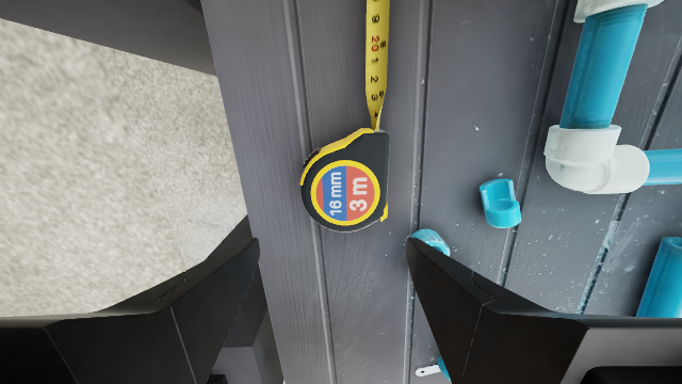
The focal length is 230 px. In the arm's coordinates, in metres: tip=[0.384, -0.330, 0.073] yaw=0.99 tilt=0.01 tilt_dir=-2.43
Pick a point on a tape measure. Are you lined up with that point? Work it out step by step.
Tape measure: pixel (339, 170)
Going straight down, the gripper lands at: (335, 217)
Error right in the image: about 0.003 m
Error up in the image: about 0.030 m
Image right, in the arm's axes = (cos(yaw), sin(yaw)) = (cos(0.99), sin(0.99)) = (0.549, 0.836)
Image up, in the arm's axes = (-sin(yaw), cos(yaw)) = (-0.836, 0.549)
Move = error right * image right + error up * image up = 0.003 * (0.549, 0.836) + 0.030 * (-0.836, 0.549) = (-0.023, 0.019) m
Goal = tip + move = (0.384, -0.330) + (-0.023, 0.019) = (0.361, -0.311) m
Distance to move = sqrt((-0.023)^2 + 0.019^2) = 0.030 m
Lined up (within 0.02 m)? 0.030 >= 0.02, so no
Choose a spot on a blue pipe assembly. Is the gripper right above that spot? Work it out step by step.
Blue pipe assembly: pixel (620, 170)
Going straight down, the gripper lands at: (335, 217)
Error right in the image: about 0.163 m
Error up in the image: about 0.032 m
Image right, in the arm's axes = (cos(yaw), sin(yaw)) = (cos(0.99), sin(0.99)) = (0.549, 0.836)
Image up, in the arm's axes = (-sin(yaw), cos(yaw)) = (-0.836, 0.549)
Move = error right * image right + error up * image up = 0.163 * (0.549, 0.836) + 0.032 * (-0.836, 0.549) = (0.063, 0.154) m
Goal = tip + move = (0.384, -0.330) + (0.063, 0.154) = (0.447, -0.176) m
Distance to move = sqrt(0.063^2 + 0.154^2) = 0.166 m
Lined up (within 0.02 m)? 0.166 >= 0.02, so no
